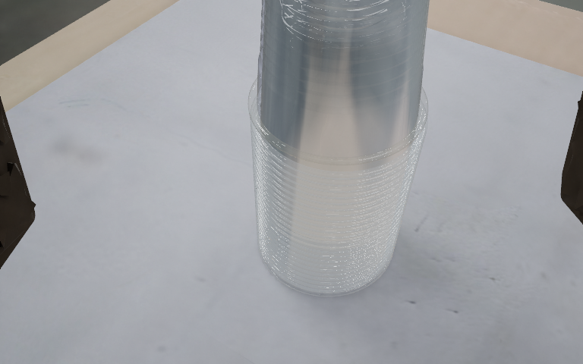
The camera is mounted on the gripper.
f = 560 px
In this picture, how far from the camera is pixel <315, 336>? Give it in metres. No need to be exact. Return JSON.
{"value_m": 0.26}
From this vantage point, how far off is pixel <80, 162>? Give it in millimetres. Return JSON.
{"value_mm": 334}
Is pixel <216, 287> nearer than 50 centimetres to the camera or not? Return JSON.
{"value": true}
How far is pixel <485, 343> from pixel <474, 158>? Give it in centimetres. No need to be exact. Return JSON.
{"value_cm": 12}
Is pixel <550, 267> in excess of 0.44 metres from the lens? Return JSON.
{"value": false}
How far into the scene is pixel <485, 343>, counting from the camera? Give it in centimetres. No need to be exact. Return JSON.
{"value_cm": 25}
